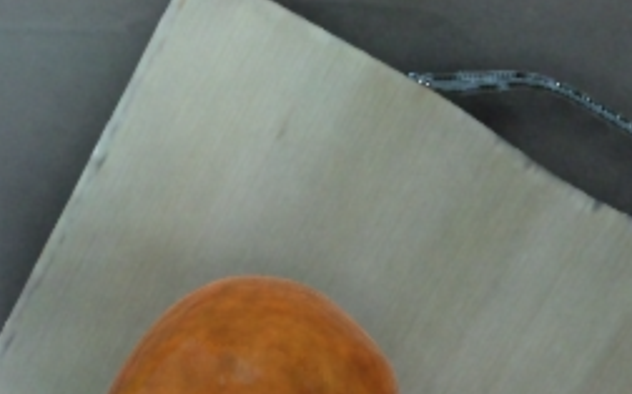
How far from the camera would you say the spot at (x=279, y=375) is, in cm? 14.9 centimeters.
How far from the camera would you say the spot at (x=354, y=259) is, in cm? 21.3 centimeters.
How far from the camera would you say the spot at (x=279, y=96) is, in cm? 20.5 centimeters.
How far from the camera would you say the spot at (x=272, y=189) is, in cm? 20.9 centimeters.
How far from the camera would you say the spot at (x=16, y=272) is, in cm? 22.4 centimeters.
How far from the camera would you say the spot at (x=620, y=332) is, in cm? 22.0 centimeters.
